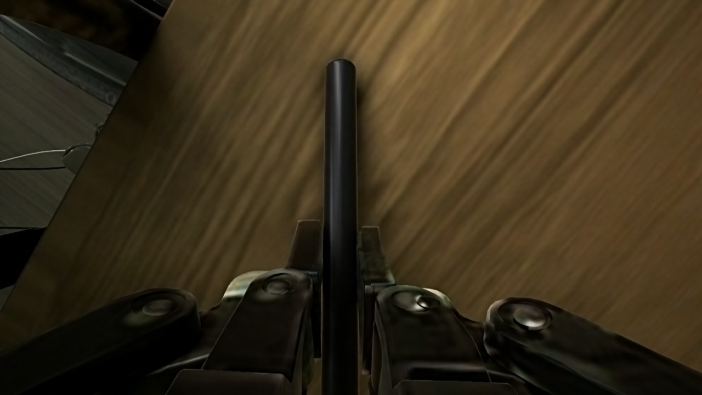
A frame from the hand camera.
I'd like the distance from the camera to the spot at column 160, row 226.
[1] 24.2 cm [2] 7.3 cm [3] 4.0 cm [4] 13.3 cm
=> [4]
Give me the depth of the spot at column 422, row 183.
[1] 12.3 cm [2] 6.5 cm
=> [1]
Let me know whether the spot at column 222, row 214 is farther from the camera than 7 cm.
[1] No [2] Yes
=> [2]
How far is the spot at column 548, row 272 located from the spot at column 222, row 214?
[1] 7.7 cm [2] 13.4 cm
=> [2]
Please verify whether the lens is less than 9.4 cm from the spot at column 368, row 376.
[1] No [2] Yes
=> [1]
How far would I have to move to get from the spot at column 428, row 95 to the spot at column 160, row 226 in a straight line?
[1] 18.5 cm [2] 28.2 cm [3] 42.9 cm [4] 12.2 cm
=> [4]
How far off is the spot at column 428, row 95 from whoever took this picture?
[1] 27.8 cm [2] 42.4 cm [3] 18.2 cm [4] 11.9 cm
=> [4]
